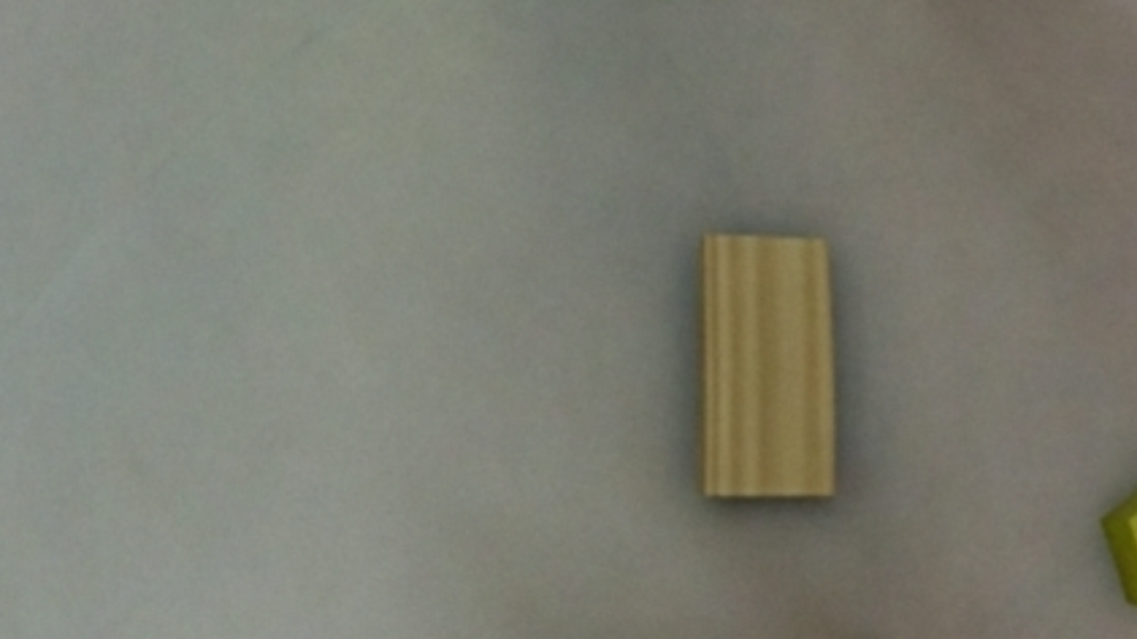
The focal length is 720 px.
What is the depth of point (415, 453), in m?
0.171
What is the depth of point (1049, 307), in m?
0.174
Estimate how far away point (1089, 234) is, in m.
0.176
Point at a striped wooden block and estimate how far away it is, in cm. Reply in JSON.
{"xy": [745, 277], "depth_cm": 16.0}
